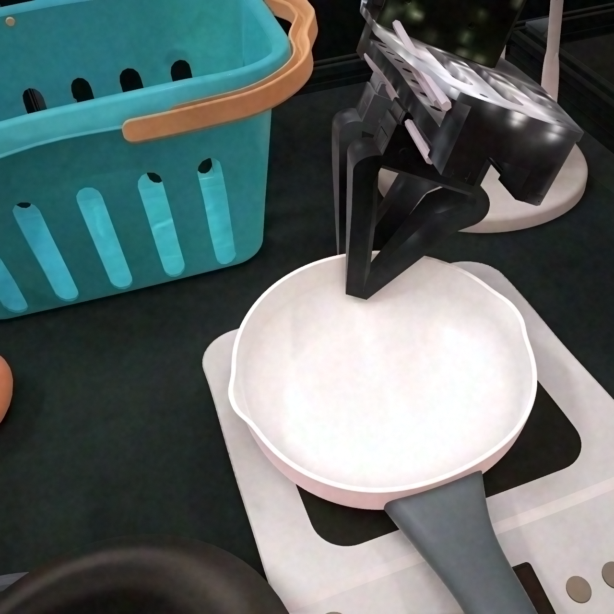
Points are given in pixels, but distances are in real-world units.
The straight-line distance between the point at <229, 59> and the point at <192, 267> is 15 centimeters.
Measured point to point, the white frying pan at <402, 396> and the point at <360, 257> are 6 centimeters apart.
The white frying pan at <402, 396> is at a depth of 29 centimeters.
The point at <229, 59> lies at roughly 46 centimeters from the camera.
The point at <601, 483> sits 26 centimeters from the camera.
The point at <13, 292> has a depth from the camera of 44 centimeters.
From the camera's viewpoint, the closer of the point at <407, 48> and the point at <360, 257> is the point at <407, 48>.
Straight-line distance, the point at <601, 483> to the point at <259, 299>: 15 centimeters.
